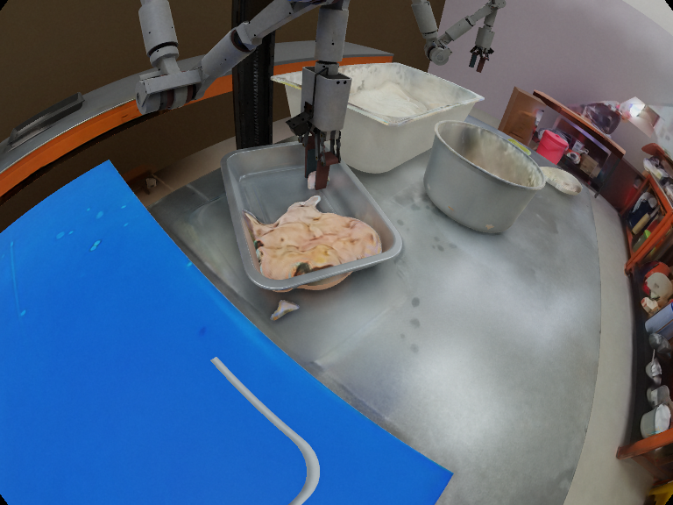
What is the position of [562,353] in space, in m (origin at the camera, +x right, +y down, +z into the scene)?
(0.355, 0.159, 0.331)

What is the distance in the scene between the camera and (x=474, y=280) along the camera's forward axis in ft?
1.340

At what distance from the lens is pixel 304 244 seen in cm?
38.5

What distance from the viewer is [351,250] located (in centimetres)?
38.6

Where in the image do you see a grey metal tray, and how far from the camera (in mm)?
(256,189), 478 mm

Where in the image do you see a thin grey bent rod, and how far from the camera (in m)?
[310,483], 0.146 m

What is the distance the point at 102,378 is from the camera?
0.524 feet

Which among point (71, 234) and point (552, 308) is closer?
point (71, 234)

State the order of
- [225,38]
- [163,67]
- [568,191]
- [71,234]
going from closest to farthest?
[71,234]
[225,38]
[163,67]
[568,191]

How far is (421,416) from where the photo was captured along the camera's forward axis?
270mm

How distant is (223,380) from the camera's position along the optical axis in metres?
0.185

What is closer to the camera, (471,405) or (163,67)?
(471,405)

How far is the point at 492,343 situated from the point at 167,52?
2.378ft

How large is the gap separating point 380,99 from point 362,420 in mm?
856

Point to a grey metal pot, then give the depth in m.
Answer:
(470, 185), 0.425 m

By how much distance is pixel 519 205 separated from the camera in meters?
0.425

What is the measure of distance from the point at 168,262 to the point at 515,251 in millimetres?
552

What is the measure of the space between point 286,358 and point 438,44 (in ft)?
3.646

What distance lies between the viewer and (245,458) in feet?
0.497

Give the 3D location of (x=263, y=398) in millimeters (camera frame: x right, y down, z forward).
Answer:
(-53, 105, 182)
